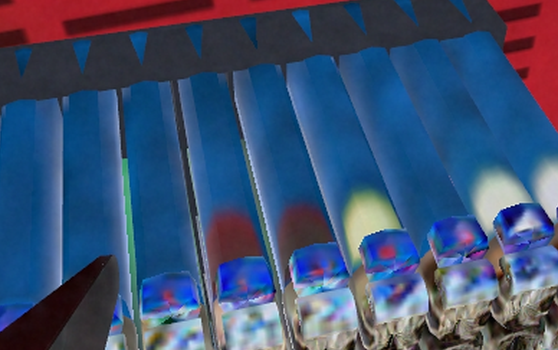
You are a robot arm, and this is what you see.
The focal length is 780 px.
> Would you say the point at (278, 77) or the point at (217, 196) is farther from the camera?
The point at (278, 77).
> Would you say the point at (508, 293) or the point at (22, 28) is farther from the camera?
The point at (22, 28).
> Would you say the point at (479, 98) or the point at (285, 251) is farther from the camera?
The point at (479, 98).
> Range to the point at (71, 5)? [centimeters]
17.1 cm.
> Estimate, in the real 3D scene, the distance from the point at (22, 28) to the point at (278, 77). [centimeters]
5.7 cm.
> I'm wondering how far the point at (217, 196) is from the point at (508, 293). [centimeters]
5.5 cm.
